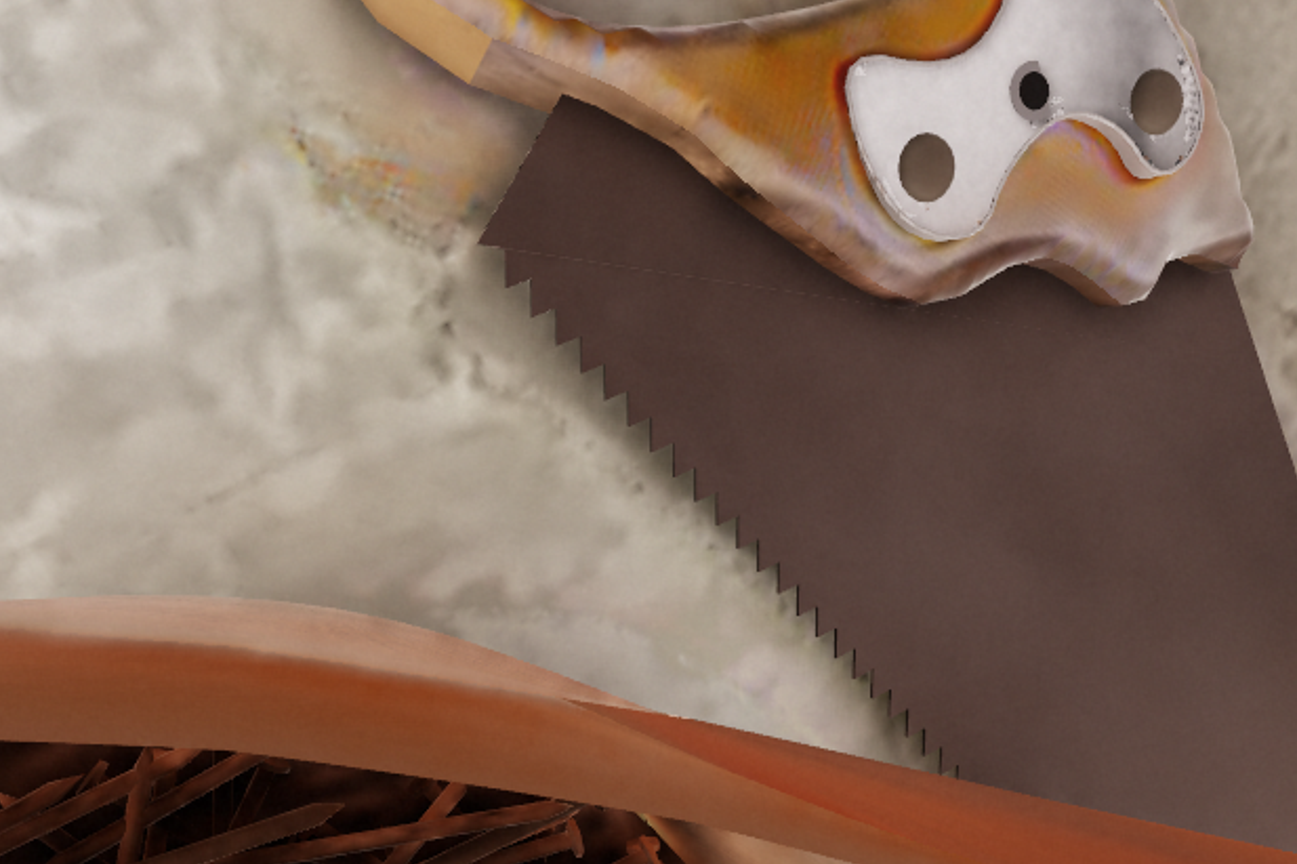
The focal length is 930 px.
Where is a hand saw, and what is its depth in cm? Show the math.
Location: (923, 158)
Edges: (626, 418), (1195, 51)
Apparent size = sqrt((1195 - 626)^2 + (418 - 51)^2) = 677 px
Actual size: about 12.2 cm
Depth = focal length * actual size / apparent size = 930 * 12.2 / 677 = 16.8 cm
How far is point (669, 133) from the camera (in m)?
0.15
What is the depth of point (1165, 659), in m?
0.21
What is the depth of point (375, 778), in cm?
13.6
